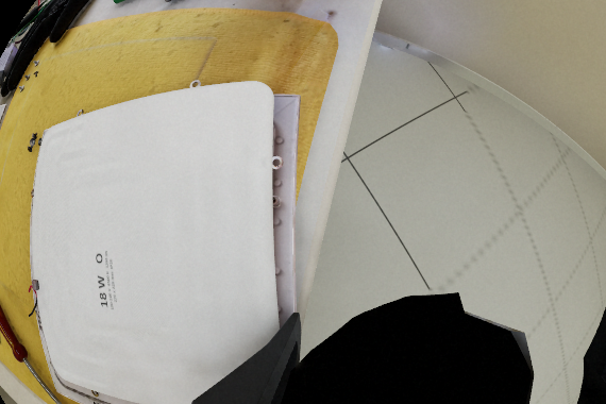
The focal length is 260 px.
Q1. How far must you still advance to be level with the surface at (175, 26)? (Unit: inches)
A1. 3.3 in

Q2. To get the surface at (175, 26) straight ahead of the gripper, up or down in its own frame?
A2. Up

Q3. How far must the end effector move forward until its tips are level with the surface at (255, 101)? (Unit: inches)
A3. 1.9 in

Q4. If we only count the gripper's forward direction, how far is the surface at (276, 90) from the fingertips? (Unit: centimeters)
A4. 6.4 cm

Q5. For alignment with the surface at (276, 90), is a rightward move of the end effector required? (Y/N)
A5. N

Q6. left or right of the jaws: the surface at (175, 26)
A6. Left

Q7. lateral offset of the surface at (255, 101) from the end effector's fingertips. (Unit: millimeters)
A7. Left: 49 mm

